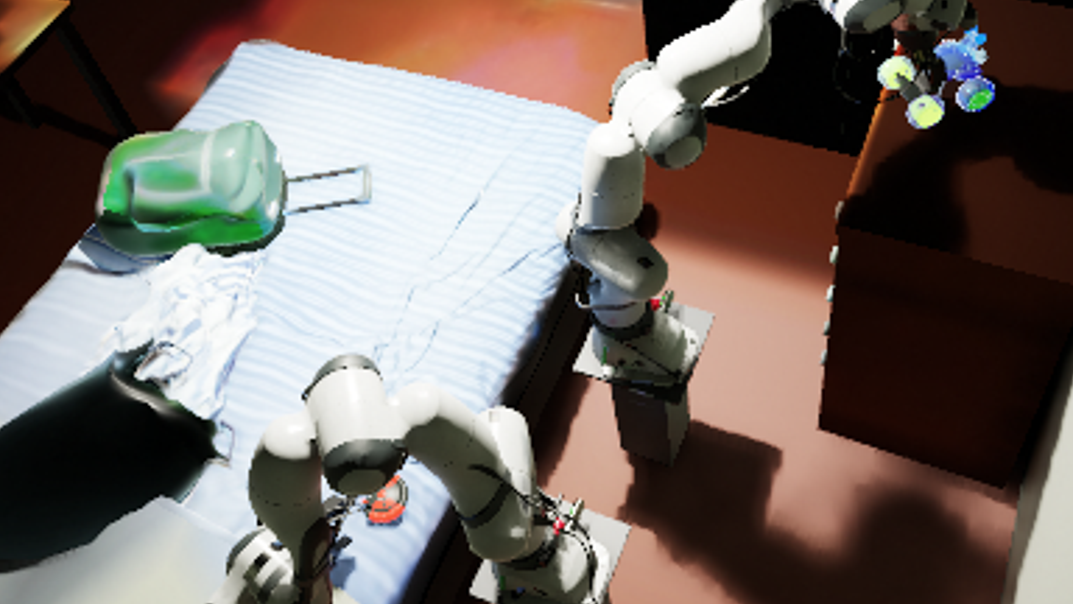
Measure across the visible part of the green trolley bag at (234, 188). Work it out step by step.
True size ~ 64.6 cm
Opposite edges: (98, 188), (371, 188)
Size in the image = 371 - 98 = 273 px
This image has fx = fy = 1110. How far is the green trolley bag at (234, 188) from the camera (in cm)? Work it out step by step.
Depth = focal length * true size / size in the image = 1110 * 64.6 / 273 = 262.7 cm
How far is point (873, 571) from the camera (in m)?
2.419
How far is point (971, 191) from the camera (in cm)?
205.2
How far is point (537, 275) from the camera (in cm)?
254.9
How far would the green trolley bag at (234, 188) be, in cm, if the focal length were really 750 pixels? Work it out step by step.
Depth = focal length * true size / size in the image = 750 * 64.6 / 273 = 177.5 cm
